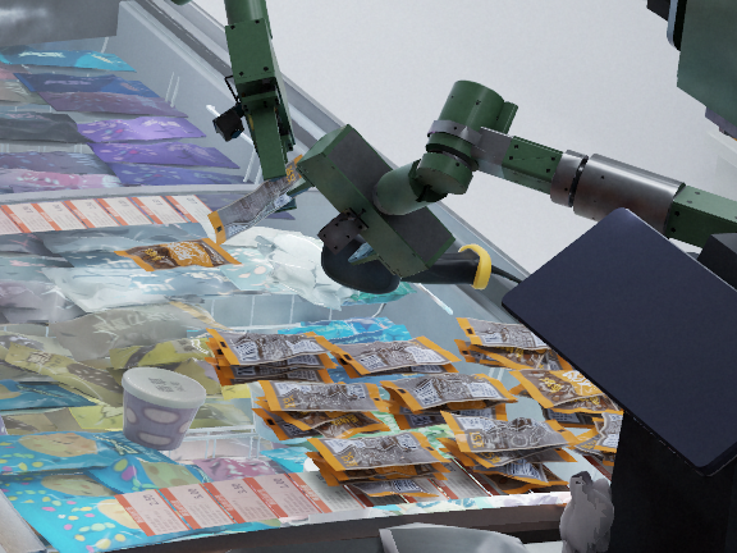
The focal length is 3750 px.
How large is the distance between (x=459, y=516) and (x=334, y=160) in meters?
0.396

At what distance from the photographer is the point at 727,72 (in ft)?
13.187

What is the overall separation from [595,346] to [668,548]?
6.80 inches

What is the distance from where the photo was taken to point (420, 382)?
363.2cm

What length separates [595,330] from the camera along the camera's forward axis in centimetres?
300.7

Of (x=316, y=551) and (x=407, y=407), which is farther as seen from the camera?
(x=407, y=407)

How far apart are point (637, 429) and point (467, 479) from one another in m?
0.478

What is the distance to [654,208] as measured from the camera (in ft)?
11.181

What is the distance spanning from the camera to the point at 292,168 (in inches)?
150.42

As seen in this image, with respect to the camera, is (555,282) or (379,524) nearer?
(555,282)

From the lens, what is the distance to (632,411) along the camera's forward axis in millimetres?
2902

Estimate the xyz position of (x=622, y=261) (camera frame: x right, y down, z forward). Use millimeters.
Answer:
(207, -12, 3060)

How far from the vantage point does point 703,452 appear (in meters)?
2.821

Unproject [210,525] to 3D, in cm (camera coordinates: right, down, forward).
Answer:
(-14.2, 22.3, 336.7)

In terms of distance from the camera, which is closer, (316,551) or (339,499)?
(316,551)

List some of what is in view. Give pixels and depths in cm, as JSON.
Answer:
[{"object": "snack packet", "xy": [177, 252], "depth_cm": 398.2}]

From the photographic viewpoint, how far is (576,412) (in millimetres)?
3671

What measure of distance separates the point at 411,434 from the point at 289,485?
0.447ft
